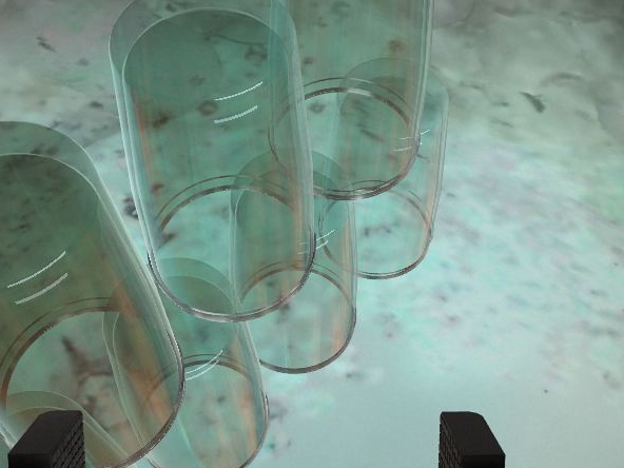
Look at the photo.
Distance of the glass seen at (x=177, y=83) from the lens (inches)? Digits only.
7.8

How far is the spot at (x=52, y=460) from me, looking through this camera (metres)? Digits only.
0.129

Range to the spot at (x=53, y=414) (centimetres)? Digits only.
14.4

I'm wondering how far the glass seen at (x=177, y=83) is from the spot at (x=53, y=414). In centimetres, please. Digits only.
9.2

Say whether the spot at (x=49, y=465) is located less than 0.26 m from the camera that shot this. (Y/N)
Y.

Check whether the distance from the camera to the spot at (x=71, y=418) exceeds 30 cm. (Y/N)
N.

